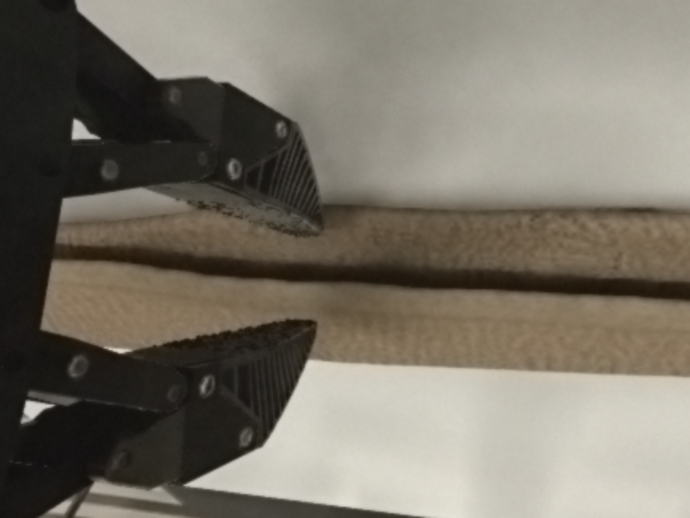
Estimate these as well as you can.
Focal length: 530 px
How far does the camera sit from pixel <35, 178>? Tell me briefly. 81 millimetres or so.
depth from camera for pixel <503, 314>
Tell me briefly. Close to 188 millimetres.
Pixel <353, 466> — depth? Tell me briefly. Around 464 millimetres.
